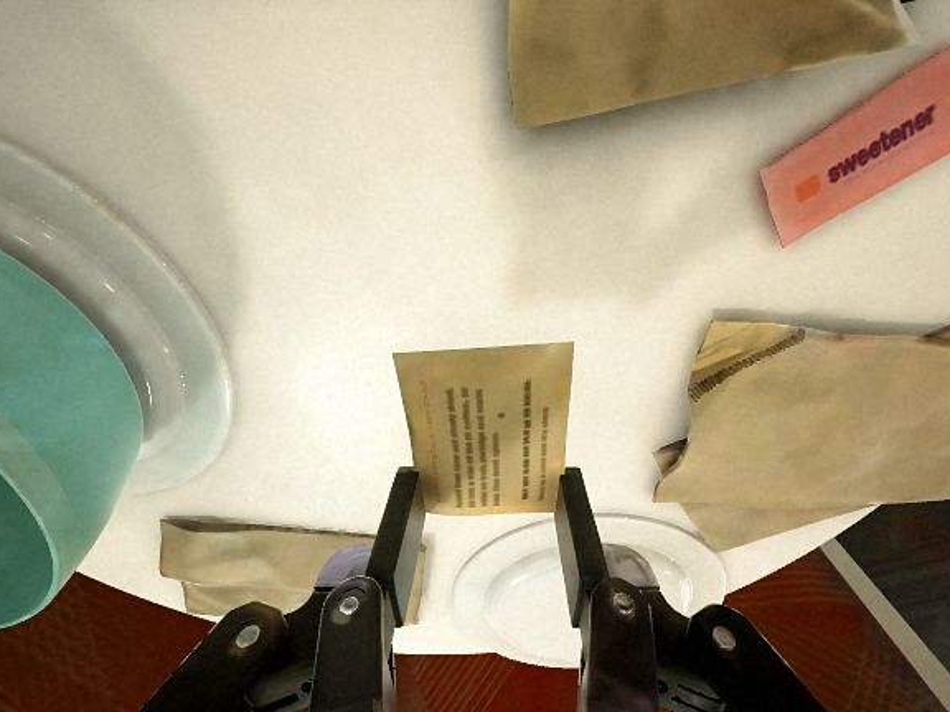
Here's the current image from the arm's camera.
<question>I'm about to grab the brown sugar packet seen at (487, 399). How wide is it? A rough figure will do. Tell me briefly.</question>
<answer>Around 0.05 metres, I'd say.</answer>
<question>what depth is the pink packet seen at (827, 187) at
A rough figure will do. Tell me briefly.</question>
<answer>About 0.14 metres from the camera.</answer>
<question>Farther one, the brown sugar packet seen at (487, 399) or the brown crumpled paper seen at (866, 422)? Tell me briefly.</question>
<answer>The brown crumpled paper, I'd say.</answer>
